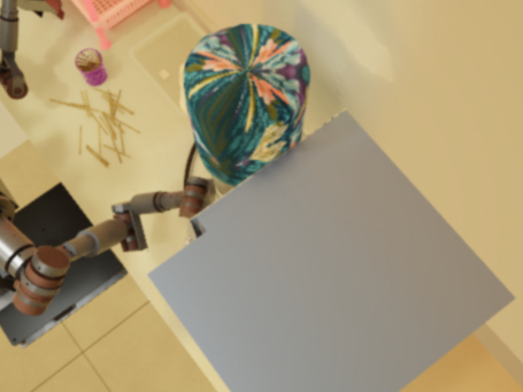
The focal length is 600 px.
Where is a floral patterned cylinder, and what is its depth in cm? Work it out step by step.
Pixel: (253, 120)
Opposite edges: (188, 118), (309, 86)
Span in the image = √((309 − 188)² + (118 − 86)²) = 125 px
True span ≈ 28.0 cm
Depth = focal length × true span ÷ span in the image = 600 × 28.0 ÷ 125 = 134.4 cm
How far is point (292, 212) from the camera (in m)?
1.337
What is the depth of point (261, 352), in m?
1.256
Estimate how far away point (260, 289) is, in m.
1.293
